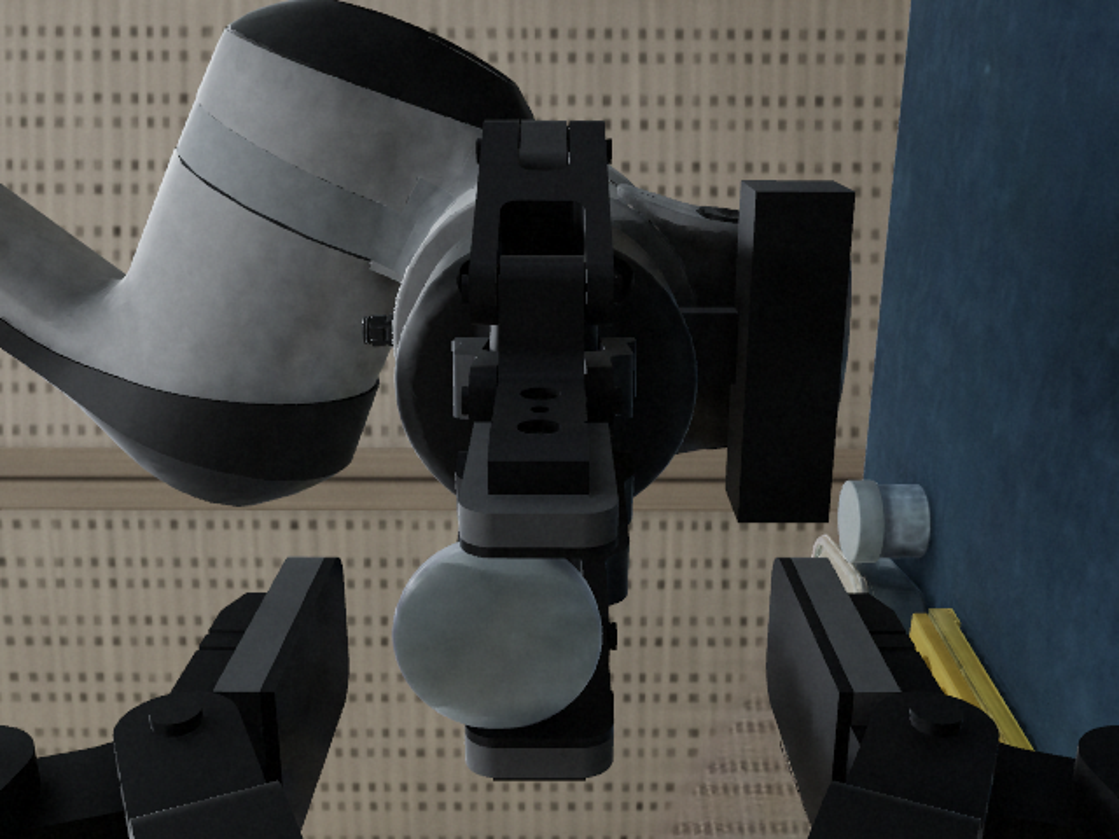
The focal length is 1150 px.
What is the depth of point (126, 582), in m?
1.137
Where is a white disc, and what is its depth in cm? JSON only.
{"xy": [462, 668], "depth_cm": 16.1}
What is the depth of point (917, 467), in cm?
76.8
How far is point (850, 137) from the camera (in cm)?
111.4
